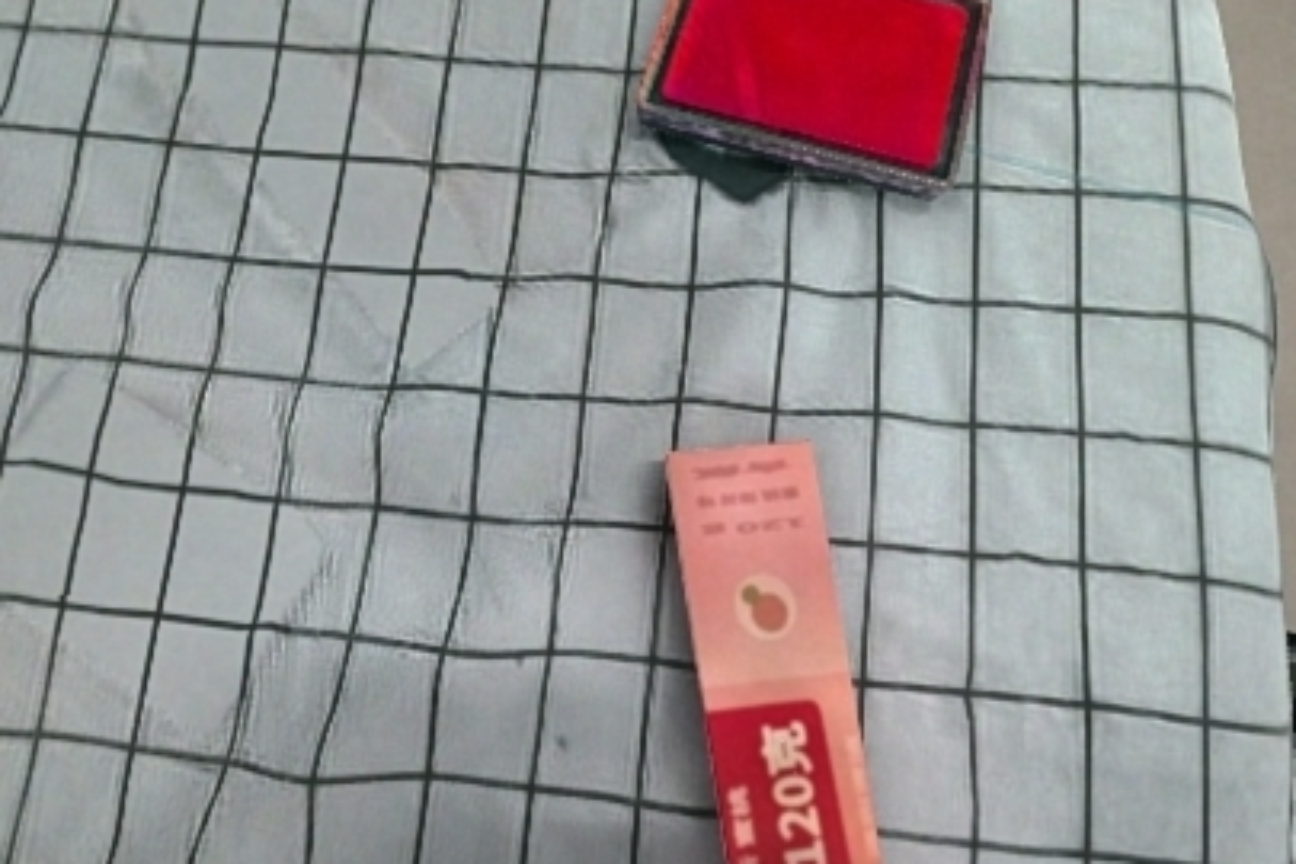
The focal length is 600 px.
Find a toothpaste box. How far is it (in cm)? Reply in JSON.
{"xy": [798, 737], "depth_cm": 18.4}
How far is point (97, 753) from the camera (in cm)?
22.4
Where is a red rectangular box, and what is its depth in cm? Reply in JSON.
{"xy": [782, 75], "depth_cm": 23.8}
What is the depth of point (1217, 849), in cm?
20.4
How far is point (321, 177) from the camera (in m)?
0.252
